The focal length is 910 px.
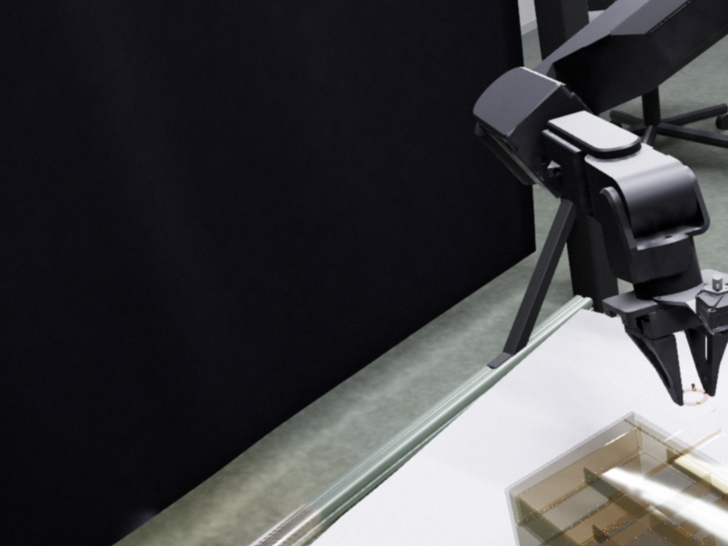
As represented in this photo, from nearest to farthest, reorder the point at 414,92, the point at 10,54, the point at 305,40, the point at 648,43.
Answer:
1. the point at 648,43
2. the point at 10,54
3. the point at 305,40
4. the point at 414,92

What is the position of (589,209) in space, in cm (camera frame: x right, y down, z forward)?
(21.3, -6.0, 85.6)

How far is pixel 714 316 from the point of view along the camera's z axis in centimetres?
67.7

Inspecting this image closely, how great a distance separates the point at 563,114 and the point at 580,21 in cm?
110.0

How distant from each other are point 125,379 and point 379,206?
65.4 centimetres

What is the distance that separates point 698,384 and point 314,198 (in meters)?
0.99

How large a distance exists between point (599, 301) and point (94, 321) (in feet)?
4.01

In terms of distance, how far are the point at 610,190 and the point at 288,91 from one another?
3.336 feet

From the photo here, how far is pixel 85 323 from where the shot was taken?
59.68 inches

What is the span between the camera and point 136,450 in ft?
5.45

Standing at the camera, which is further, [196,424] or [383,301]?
[383,301]

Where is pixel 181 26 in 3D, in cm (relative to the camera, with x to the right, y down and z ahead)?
(-30.4, -41.2, 151.7)

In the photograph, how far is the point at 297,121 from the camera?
5.597ft

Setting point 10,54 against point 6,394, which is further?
point 6,394

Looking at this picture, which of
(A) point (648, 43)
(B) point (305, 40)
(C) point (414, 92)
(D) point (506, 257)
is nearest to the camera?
(A) point (648, 43)

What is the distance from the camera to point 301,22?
1.66 m

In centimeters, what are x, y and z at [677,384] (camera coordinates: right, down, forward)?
(26.8, 9.5, 77.4)

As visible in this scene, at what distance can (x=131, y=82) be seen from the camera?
1468 millimetres

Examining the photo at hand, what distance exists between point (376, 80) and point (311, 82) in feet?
0.62

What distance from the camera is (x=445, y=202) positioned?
208.1 cm

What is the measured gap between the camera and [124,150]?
1.47 metres

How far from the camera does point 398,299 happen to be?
2.06m
